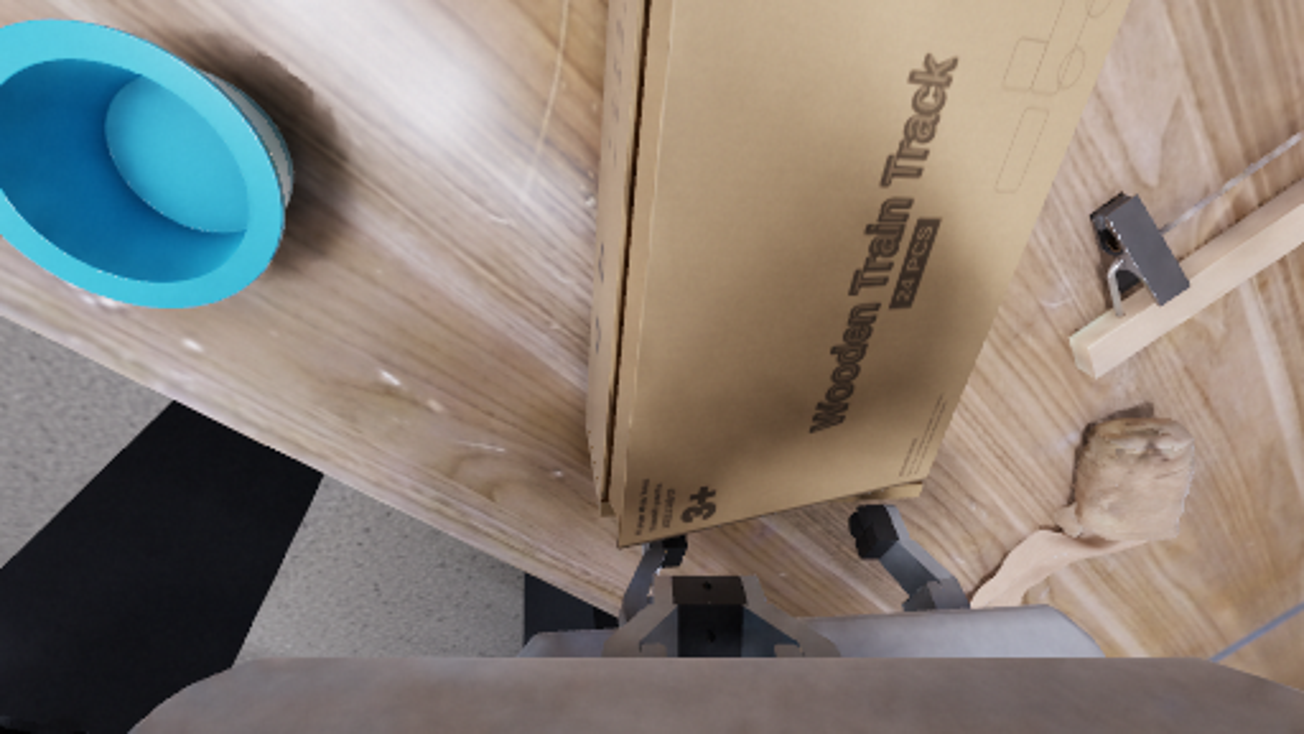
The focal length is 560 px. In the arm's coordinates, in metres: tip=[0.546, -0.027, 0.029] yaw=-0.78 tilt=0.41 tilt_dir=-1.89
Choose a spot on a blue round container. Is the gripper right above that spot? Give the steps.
Blue round container: at (128, 118)
Going straight down, the gripper lands at: (674, 507)
Gap right in the image: about -0.161 m
Gap up in the image: about 0.118 m
Image right, in the arm's axes = (cos(yaw), sin(yaw)) = (cos(-0.78), sin(-0.78)) = (0.711, -0.703)
Image up, in the arm's axes = (-sin(yaw), cos(yaw)) = (0.703, 0.711)
Move = gap right * image right + gap up * image up = -0.161 * (0.711, -0.703) + 0.118 * (0.703, 0.711) = (-0.032, 0.197) m
Goal = tip + move = (0.546, -0.027) + (-0.032, 0.197) = (0.514, 0.170) m
Distance to move = sqrt((-0.032)^2 + 0.197^2) = 0.200 m
Lined up (within 0.02 m)? 0.200 >= 0.02, so no
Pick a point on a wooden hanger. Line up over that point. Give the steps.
Wooden hanger: at (1126, 248)
Going straight down, the gripper lands at: (674, 507)
Gap right in the image: about 0.234 m
Gap up in the image: about 0.054 m
Image right, in the arm's axes = (cos(yaw), sin(yaw)) = (cos(-0.78), sin(-0.78)) = (0.711, -0.703)
Image up, in the arm's axes = (-sin(yaw), cos(yaw)) = (0.703, 0.711)
Move = gap right * image right + gap up * image up = 0.234 * (0.711, -0.703) + 0.054 * (0.703, 0.711) = (0.204, -0.126) m
Goal = tip + move = (0.546, -0.027) + (0.204, -0.126) = (0.750, -0.153) m
Distance to move = sqrt(0.204^2 + (-0.126)^2) = 0.240 m
Lined up already (within 0.02 m)? 0.240 >= 0.02, so no
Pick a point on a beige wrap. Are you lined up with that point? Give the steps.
Beige wrap: at (1132, 475)
Going straight down, the gripper lands at: (674, 507)
Gap right in the image: about 0.287 m
Gap up in the image: about -0.080 m (measured parallel to the ground, though from here the point appears above the landing spot)
Image right, in the arm's axes = (cos(yaw), sin(yaw)) = (cos(-0.78), sin(-0.78)) = (0.711, -0.703)
Image up, in the arm's axes = (-sin(yaw), cos(yaw)) = (0.703, 0.711)
Move = gap right * image right + gap up * image up = 0.287 * (0.711, -0.703) + (-0.080) * (0.703, 0.711) = (0.148, -0.259) m
Goal = tip + move = (0.546, -0.027) + (0.148, -0.259) = (0.694, -0.286) m
Distance to move = sqrt(0.148^2 + (-0.259)^2) = 0.298 m
Lined up (within 0.02 m)? 0.298 >= 0.02, so no
